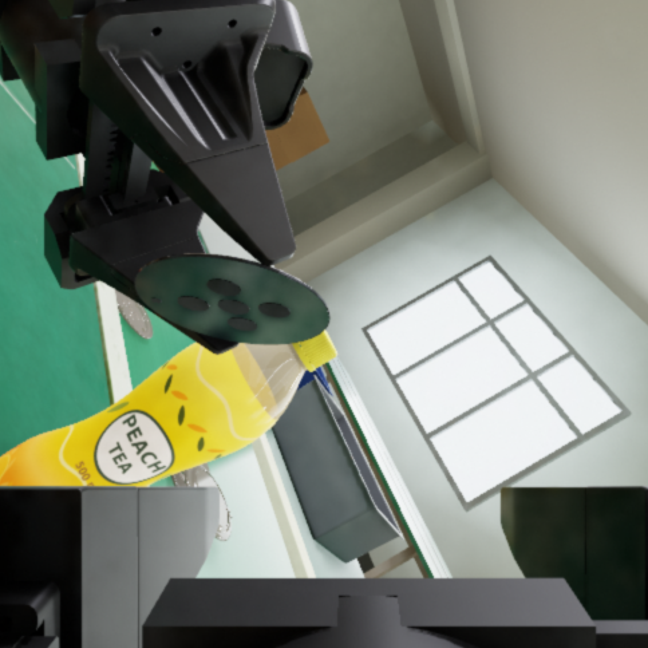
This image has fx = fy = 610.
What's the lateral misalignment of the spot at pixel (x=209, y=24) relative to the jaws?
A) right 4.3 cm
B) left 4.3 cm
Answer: B
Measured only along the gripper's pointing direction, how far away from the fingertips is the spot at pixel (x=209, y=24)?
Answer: 0.7 cm
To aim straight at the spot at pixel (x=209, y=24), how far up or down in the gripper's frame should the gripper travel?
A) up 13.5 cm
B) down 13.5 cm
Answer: A
